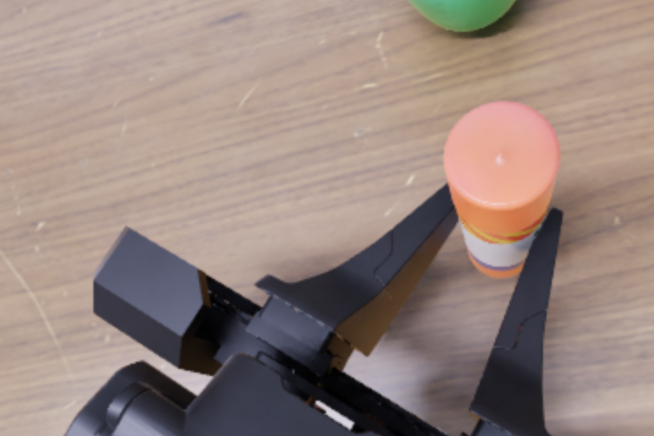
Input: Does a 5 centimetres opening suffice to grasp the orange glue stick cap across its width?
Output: yes
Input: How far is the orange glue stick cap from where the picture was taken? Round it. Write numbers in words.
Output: fourteen centimetres
